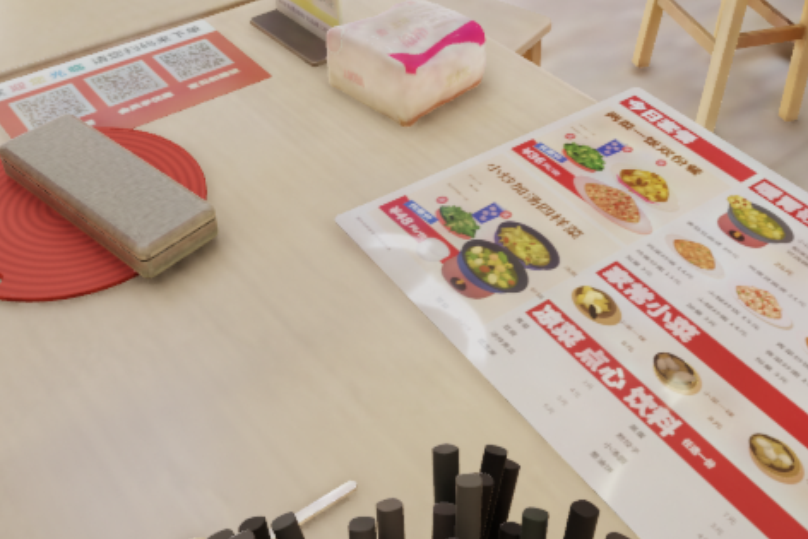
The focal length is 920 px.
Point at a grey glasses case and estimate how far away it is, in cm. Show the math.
Pixel: (76, 173)
Opposite edges: (80, 229), (135, 154)
Span in pixels = sqrt((135 - 80)^2 + (229 - 154)^2) = 93 px
Real span ≈ 6.2 cm
Distance = focal length * real span / span in pixels = 920 * 6.2 / 93 = 61.3 cm
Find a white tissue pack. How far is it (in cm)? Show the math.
Pixel: (433, 57)
Opposite edges: (339, 88), (484, 34)
Span in pixels = sqrt((484 - 339)^2 + (88 - 34)^2) = 155 px
Real span ≈ 12.6 cm
Distance = focal length * real span / span in pixels = 920 * 12.6 / 155 = 74.8 cm
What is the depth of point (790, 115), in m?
2.060
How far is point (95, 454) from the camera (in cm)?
47.9
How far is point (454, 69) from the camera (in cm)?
73.3
